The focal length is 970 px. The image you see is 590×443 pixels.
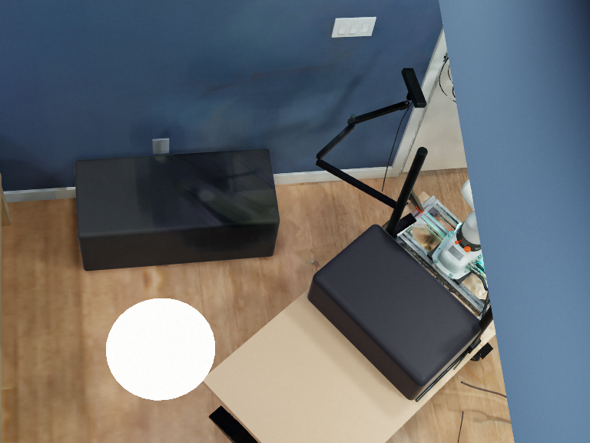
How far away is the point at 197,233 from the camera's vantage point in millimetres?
4264

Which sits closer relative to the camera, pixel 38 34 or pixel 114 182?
pixel 38 34

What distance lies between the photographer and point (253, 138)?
4397 mm

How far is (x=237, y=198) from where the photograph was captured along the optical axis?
14.157ft

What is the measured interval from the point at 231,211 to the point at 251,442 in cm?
100.1

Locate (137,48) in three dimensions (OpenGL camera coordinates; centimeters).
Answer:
(-60.3, 66.1, -372.9)

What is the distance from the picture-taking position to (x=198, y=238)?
14.115 feet

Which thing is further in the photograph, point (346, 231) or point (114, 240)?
point (346, 231)

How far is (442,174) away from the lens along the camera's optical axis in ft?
16.080

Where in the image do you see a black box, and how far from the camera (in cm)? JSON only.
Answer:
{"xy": [140, 191], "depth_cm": 427.7}

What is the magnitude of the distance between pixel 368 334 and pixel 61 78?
156.7cm

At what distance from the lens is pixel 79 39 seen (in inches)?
143.06

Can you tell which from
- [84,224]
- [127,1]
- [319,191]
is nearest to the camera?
[127,1]

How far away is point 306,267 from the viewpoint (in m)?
4.573

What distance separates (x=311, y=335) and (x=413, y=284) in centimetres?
42.8

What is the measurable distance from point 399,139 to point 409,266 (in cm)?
115.1

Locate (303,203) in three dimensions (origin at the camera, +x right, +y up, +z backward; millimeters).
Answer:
(43, 88, -4736)

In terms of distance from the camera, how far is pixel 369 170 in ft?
15.664
